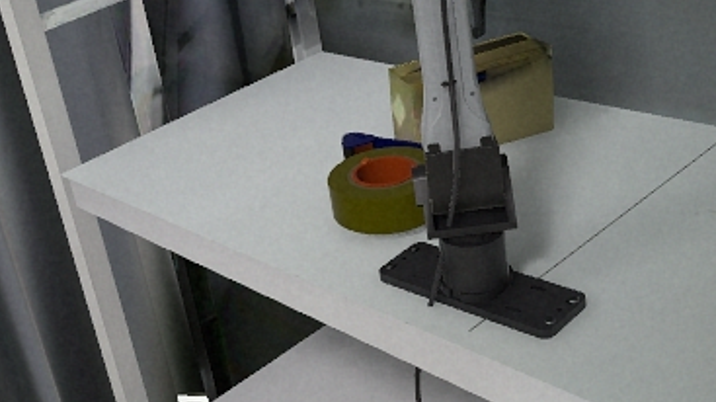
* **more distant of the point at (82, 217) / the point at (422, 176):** The point at (82, 217).
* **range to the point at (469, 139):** 955 millimetres.
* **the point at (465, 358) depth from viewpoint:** 967 millimetres.
